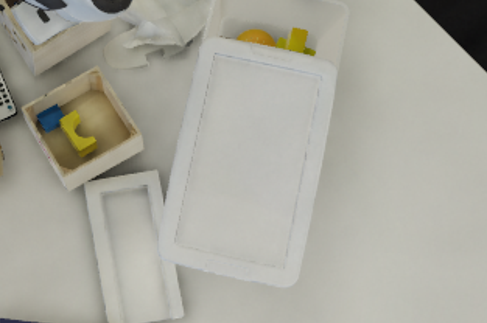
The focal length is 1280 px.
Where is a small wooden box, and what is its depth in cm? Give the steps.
Position in the image: (70, 170)
Edges: (59, 87), (108, 169)
Apparent size = sqrt((108 - 59)**2 + (169 - 87)**2) = 96 px
Real size ~ 14.2 cm
Distance = focal length * real size / apparent size = 1280 * 14.2 / 96 = 189.3 cm
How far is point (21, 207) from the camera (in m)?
1.931
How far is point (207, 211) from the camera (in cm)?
180.6
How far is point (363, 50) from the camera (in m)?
1.973
